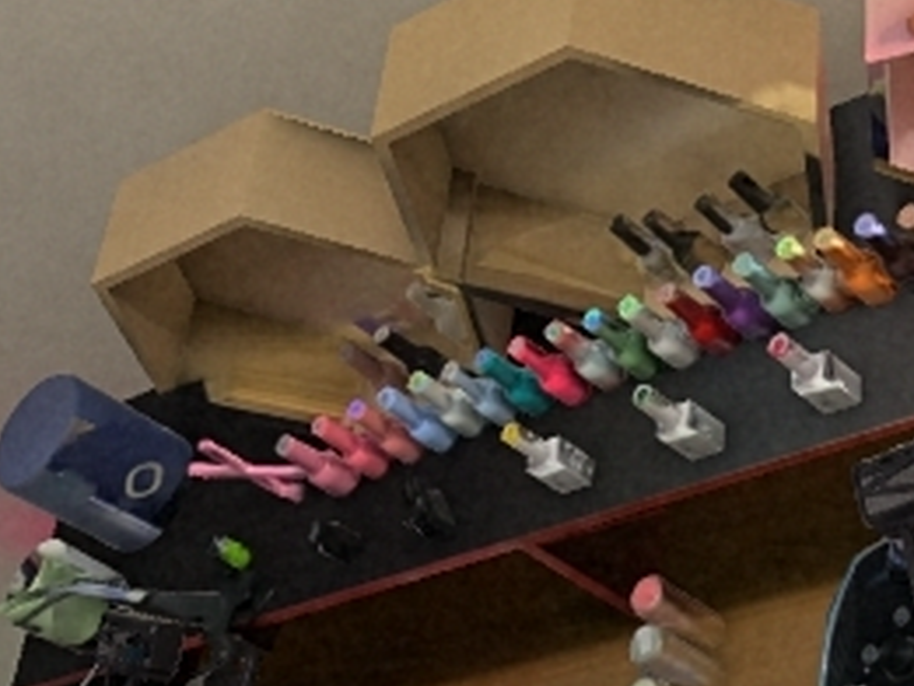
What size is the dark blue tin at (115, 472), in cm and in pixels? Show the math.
True span ≈ 17.6 cm
Opposite edges: (7, 416), (181, 507)
Span in the image = √((181 - 7)² + (507 - 416)²) = 196 px
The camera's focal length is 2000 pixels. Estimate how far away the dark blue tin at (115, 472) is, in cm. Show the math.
Depth = focal length · true span / span in the image = 2000 · 17.6 / 196 = 179.6 cm
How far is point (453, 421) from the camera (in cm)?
156.1
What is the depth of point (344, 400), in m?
1.684
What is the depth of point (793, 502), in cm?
156.7
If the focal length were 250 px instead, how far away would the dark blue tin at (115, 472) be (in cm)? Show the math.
Depth = focal length · true span / span in the image = 250 · 17.6 / 196 = 22.4 cm
